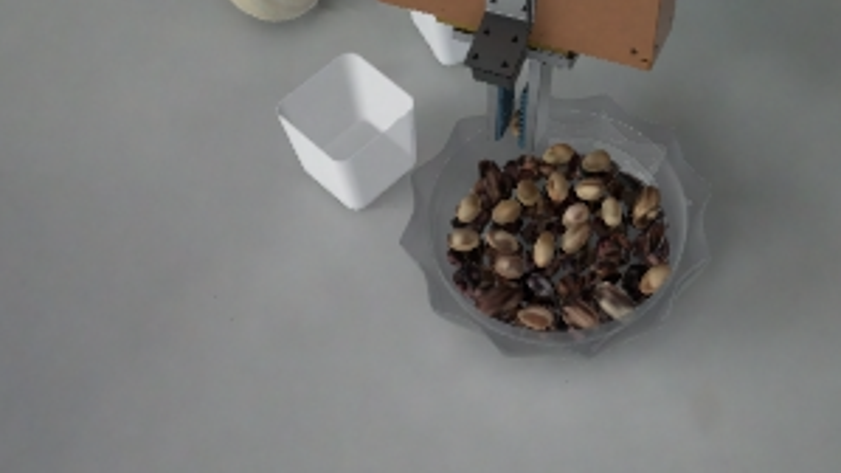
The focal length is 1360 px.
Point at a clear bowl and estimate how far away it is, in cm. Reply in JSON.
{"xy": [448, 184], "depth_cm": 82.6}
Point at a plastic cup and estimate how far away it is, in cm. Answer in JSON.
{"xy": [352, 99], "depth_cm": 88.2}
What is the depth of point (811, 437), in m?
0.765
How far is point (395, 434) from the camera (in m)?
0.772
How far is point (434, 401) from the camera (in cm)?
78.3
